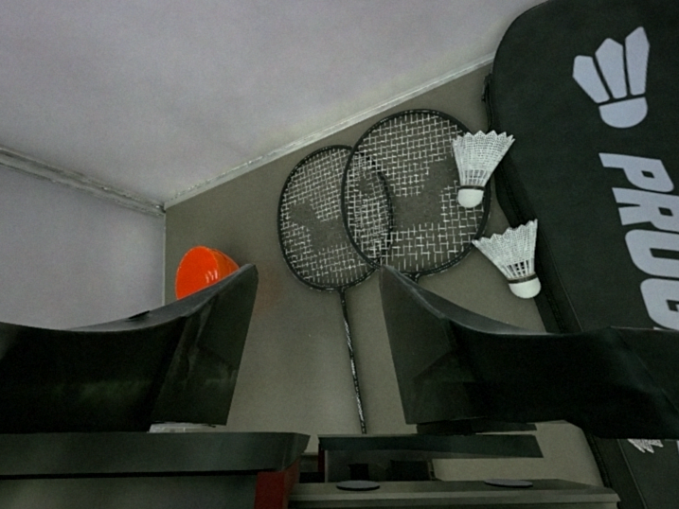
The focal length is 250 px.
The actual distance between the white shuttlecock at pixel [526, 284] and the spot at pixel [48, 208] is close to thirty inches.
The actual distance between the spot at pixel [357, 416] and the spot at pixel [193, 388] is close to thirteen inches.
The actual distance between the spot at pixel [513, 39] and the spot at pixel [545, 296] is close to thirteen inches.
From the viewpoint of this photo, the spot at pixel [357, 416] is thirteen inches away.
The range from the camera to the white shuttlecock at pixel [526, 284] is eleven inches.
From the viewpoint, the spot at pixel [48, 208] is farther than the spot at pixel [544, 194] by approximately six inches.
